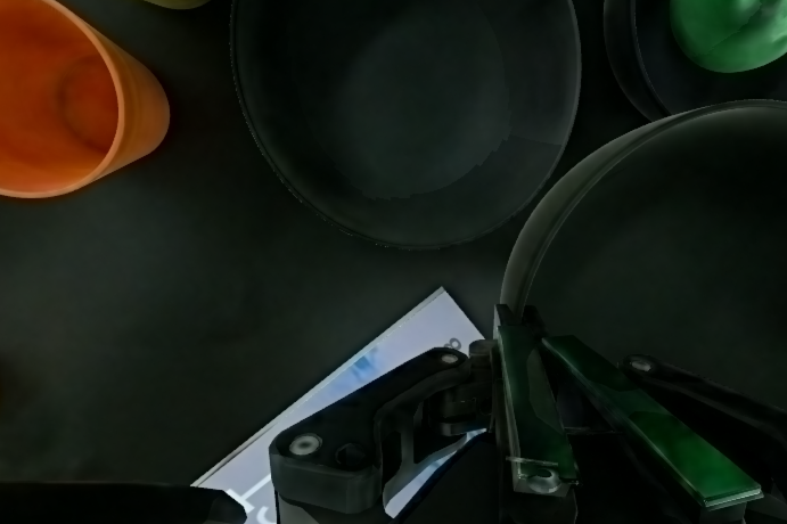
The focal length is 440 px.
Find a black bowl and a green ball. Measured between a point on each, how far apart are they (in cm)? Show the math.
Black bowl: at (464, 34), depth ≈ 25.7 cm
Green ball: at (755, 1), depth ≈ 21.6 cm
Difference across the image ≈ 14.0 cm
Depth difference = 25.7 − 21.6 = 4.1 cm
Straight-line distance = √(difference across the image² + depth difference²) = √(14.0² + 4.1²) = 14.6 cm
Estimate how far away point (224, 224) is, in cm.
26.9
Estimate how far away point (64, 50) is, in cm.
21.6
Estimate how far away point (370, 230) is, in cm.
23.0
